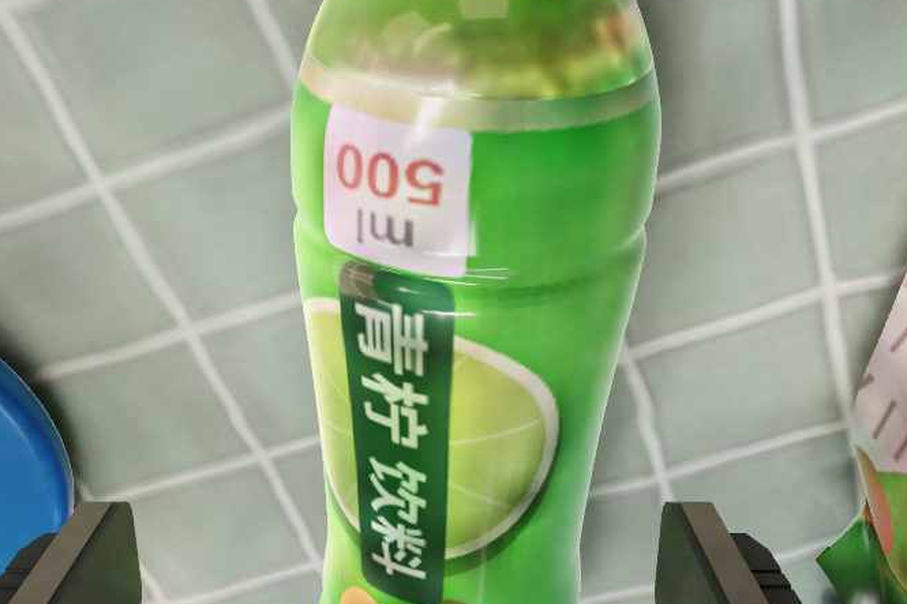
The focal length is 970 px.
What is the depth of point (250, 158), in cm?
20.6
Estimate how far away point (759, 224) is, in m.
0.213
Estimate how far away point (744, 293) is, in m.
0.222
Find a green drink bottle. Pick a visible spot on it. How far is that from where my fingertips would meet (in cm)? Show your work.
Where the fingertips would meet: at (398, 532), depth ≈ 16.4 cm
Green drink bottle: at (416, 188), depth ≈ 14.4 cm
Ahead = object depth - fingertip depth = 14.4 - 16.4 = -2.0 cm
Right of the fingertips ≈ 0.3 cm
Down from the fingertips ≈ -5.4 cm
Straight-line distance = √(ahead² + right² + down²) = √((-2.0)² + 0.3² + (-5.4)²) = 5.8 cm
